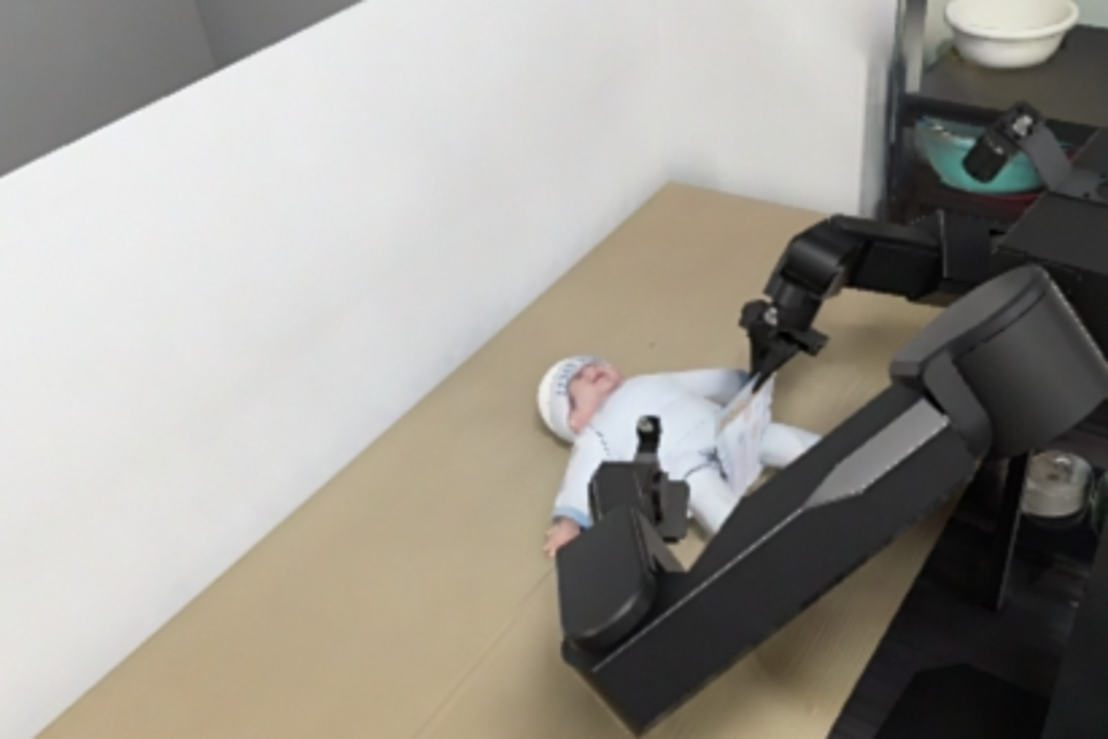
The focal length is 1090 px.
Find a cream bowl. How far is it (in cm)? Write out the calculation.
Position in the image: (1025, 36)
Endpoints: (952, 28), (1070, 28)
Span in pixels = 1070 - 952 = 118 px
True span ~ 18.9 cm
Distance from the camera = focal length * true span / span in pixels = 1090 * 18.9 / 118 = 174.6 cm
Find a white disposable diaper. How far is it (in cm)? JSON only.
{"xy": [737, 438], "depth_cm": 138.6}
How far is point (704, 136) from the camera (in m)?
2.098
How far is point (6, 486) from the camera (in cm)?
114.8
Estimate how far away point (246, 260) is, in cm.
133.7
